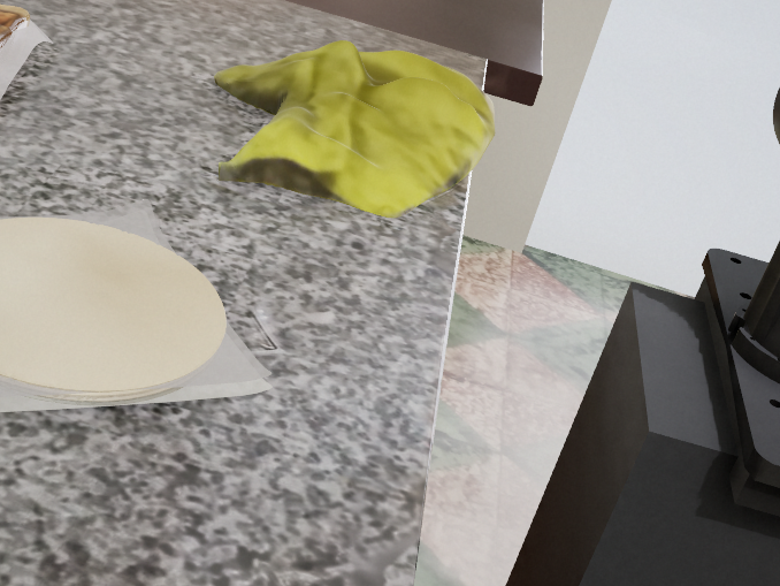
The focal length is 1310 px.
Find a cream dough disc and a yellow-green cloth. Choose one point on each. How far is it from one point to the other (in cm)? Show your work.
Cream dough disc: at (75, 293), depth ≈ 49.6 cm
Yellow-green cloth: at (396, 113), depth ≈ 69.7 cm
Offset across the image ≈ 17.1 cm
Depth offset = 69.7 − 49.6 = 20.1 cm
Straight-line distance = √(offset across the image² + depth offset²) = √(17.1² + 20.1²) = 26.4 cm
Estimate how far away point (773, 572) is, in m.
0.57
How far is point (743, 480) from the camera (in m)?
0.52
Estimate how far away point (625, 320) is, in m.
0.65
